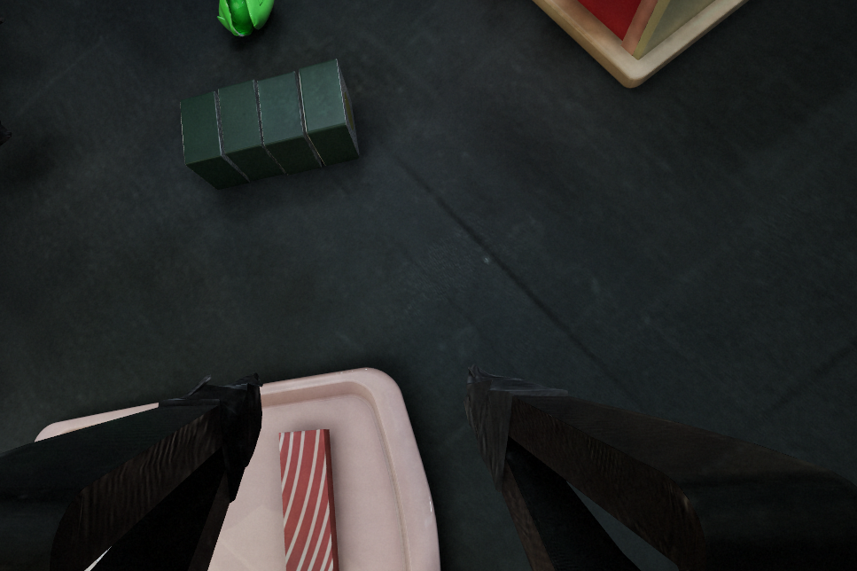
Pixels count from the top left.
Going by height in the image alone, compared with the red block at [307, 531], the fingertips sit higher.
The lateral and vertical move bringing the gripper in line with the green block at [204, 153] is 3 inches left and 2 inches up.
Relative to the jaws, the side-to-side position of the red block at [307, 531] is 1 inch left.
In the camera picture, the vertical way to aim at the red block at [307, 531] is down.
